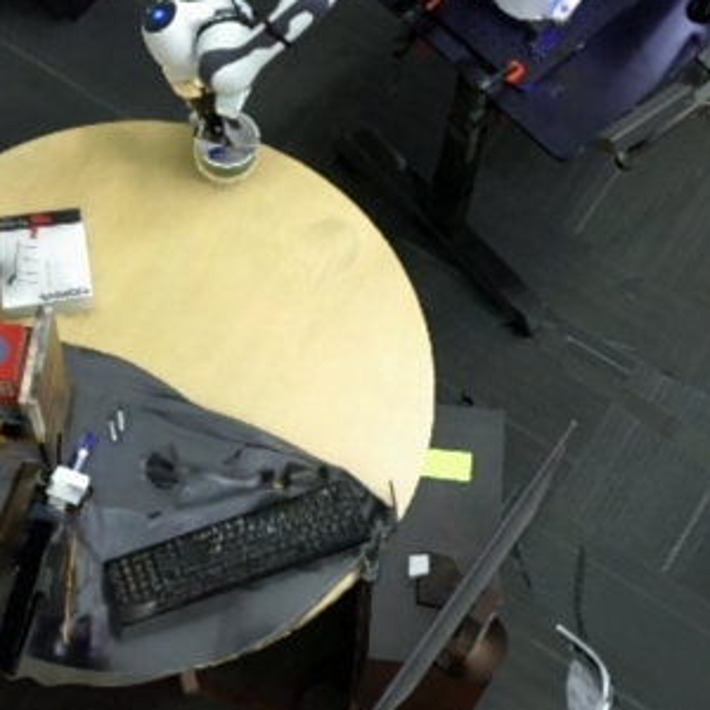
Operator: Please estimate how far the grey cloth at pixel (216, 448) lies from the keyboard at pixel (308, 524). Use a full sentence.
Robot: The straight-line distance between the grey cloth at pixel (216, 448) and the keyboard at pixel (308, 524) is 0.23 metres.
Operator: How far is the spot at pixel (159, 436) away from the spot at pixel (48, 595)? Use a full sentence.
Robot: distance from the spot at pixel (159, 436) to the spot at pixel (48, 595) is roughly 0.35 metres
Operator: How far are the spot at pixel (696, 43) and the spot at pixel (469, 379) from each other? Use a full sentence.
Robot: A string stretched from the spot at pixel (696, 43) to the spot at pixel (469, 379) would measure 0.95 metres.
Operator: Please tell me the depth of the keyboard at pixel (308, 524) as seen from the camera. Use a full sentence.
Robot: From the lens, the keyboard at pixel (308, 524) is about 3.03 metres away.
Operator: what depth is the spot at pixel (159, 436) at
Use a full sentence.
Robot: From where the picture was taken, the spot at pixel (159, 436) is about 3.14 metres away.
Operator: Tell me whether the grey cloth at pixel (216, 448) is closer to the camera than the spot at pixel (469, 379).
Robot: Yes
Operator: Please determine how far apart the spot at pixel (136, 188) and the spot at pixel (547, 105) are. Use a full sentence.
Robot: The direct distance between the spot at pixel (136, 188) and the spot at pixel (547, 105) works out to 0.78 metres.
